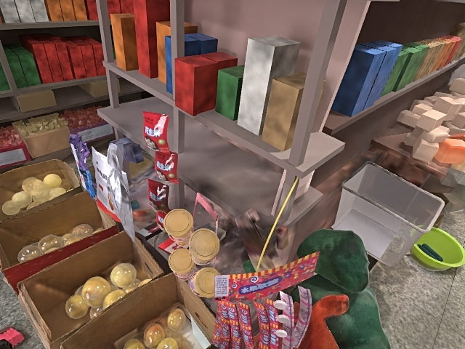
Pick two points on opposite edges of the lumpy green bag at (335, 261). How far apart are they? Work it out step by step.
Actual span ~ 23.8 cm
Opposite edges: (325, 278), (353, 232)
Apparent span = sqrt((353 - 325)**2 + (278 - 232)**2) = 54 px
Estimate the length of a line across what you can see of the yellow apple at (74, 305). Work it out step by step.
Actual span ~ 8.8 cm
Opposite edges: (69, 298), (82, 316)
Apparent span = sqrt((82 - 69)**2 + (316 - 298)**2) = 22 px
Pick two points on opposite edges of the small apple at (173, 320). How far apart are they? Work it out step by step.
Actual span ~ 7.3 cm
Opposite edges: (167, 320), (185, 320)
Apparent span = 185 - 167 = 18 px
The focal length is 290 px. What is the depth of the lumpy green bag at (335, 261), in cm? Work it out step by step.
Depth = focal length * actual span / apparent span = 290 * 23.8 / 54 = 127.8 cm
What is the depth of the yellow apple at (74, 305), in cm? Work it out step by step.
Depth = focal length * actual span / apparent span = 290 * 8.8 / 22 = 116.0 cm
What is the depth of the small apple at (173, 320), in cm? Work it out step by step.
Depth = focal length * actual span / apparent span = 290 * 7.3 / 18 = 117.6 cm
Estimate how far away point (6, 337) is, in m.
1.215
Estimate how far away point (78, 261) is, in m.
1.110
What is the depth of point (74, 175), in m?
1.508
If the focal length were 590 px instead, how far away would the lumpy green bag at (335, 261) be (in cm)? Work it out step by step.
Depth = focal length * actual span / apparent span = 590 * 23.8 / 54 = 260.0 cm
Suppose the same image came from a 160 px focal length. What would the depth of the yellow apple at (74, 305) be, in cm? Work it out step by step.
Depth = focal length * actual span / apparent span = 160 * 8.8 / 22 = 64.0 cm
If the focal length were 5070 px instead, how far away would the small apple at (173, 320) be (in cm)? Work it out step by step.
Depth = focal length * actual span / apparent span = 5070 * 7.3 / 18 = 2056.2 cm
